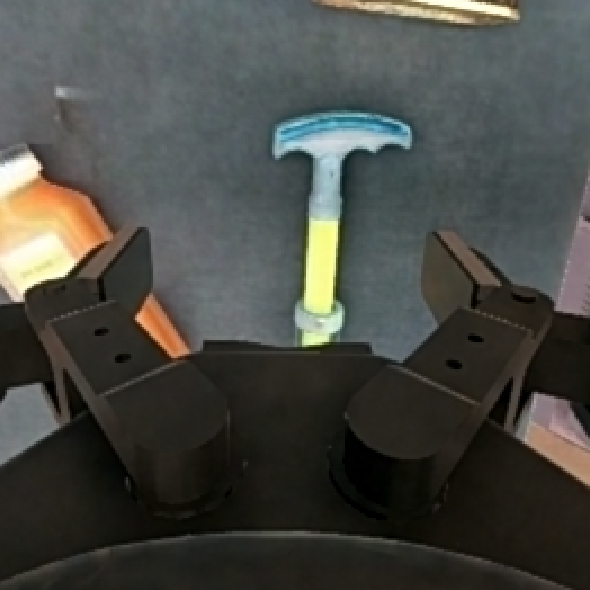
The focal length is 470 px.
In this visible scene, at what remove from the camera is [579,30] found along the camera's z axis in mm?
230

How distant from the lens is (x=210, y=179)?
0.267 metres

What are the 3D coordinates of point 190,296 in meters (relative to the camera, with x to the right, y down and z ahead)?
(-0.070, -0.006, 0.306)

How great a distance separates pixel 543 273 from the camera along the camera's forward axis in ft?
0.992

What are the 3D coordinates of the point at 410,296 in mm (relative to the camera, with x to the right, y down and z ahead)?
(73, -7, 309)

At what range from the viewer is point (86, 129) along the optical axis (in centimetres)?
25.0

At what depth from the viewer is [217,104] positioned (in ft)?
0.803

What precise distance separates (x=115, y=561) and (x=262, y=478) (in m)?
0.037

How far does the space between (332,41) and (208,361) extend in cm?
21.2

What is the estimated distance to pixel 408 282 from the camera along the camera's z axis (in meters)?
0.304

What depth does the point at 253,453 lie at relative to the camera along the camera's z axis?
66 mm

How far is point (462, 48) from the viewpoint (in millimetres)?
233

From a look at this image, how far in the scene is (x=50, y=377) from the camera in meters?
0.104

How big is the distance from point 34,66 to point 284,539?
0.287 metres

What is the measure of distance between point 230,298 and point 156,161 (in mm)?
100

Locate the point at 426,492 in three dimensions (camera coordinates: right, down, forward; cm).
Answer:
(1.5, 2.1, 5.9)
